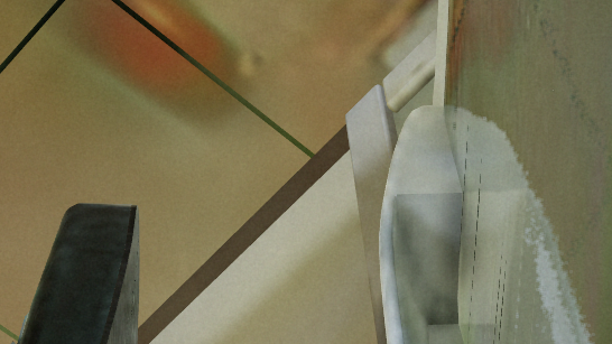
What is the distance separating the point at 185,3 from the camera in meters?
1.443

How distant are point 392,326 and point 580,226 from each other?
0.089m

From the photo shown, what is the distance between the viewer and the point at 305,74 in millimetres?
1483

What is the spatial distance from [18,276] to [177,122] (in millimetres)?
238

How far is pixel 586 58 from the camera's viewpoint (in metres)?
0.230

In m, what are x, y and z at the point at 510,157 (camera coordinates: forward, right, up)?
(0.295, 0.038, 0.003)

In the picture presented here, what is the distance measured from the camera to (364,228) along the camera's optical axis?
131.1cm

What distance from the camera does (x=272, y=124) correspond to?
1506 mm

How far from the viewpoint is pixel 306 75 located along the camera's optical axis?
4.867 ft

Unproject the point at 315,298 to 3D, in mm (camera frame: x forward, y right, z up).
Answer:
(1374, 8, -111)

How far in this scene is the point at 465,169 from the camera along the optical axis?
1.172ft

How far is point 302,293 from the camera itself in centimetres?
140.3

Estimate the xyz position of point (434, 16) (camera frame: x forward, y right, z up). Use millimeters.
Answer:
(1461, 119, 144)

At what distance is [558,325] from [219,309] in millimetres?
1284

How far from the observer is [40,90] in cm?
147.8
